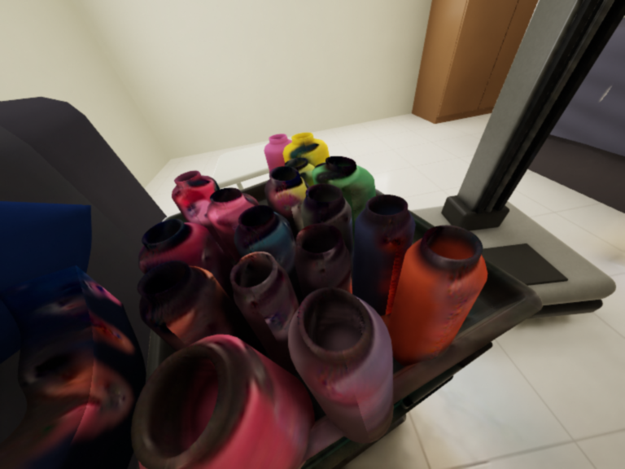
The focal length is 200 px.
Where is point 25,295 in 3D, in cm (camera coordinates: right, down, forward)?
(-23.7, 5.0, 16.8)

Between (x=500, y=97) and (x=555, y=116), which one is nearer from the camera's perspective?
(x=555, y=116)

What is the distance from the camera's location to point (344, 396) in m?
0.07

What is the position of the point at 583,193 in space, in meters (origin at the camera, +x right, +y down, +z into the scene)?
(1.487, -0.225, 1.112)

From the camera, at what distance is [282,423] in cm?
7.8

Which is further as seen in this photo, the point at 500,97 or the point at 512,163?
the point at 512,163

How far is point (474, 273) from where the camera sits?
0.276 feet

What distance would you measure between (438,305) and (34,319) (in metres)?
0.27

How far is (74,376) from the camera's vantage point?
123mm

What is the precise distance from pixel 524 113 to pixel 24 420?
0.90 metres

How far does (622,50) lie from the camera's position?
2.916 ft

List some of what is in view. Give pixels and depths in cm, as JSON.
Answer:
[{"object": "mauve cylinder", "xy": [361, 371], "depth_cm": 6.7}]

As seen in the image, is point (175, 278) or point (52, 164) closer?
point (175, 278)

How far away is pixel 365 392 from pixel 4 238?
1.163 ft

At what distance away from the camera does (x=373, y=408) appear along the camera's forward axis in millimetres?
81

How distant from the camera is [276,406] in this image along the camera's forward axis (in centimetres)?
7.5

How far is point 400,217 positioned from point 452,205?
2.721ft

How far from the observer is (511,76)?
20.63 inches
